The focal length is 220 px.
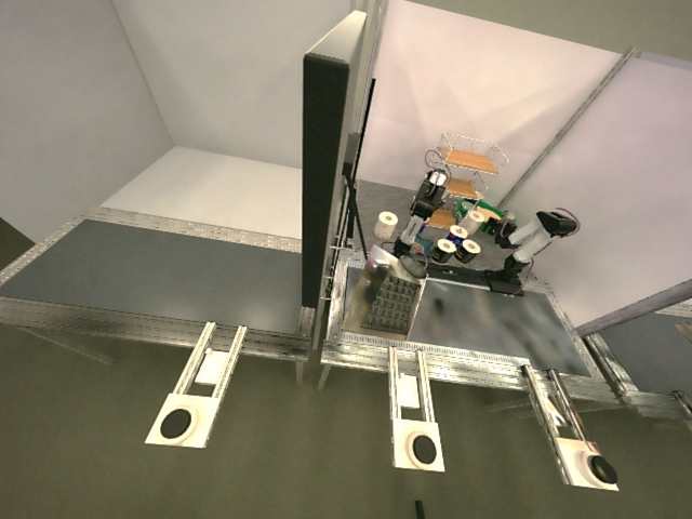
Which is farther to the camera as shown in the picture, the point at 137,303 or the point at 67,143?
the point at 67,143

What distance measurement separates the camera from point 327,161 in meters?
0.13

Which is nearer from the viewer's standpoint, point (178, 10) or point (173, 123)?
point (178, 10)

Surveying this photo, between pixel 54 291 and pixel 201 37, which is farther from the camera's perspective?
pixel 201 37

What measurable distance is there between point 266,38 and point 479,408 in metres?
2.56

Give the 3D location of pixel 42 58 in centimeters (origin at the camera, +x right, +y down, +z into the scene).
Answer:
(-121.0, -80.0, 89.0)

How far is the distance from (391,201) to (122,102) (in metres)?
1.65

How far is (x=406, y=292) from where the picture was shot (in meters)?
0.65

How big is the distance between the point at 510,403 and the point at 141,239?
7.271ft

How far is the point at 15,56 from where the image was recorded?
820mm

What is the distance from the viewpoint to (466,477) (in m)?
1.29

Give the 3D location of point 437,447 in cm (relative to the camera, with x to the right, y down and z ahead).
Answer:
(28.6, 58.8, 69.9)

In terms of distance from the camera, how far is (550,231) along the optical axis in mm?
962

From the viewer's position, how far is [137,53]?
4.032ft

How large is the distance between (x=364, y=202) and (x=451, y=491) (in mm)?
1760

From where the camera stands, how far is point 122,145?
1261 millimetres

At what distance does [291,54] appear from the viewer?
118.4 cm
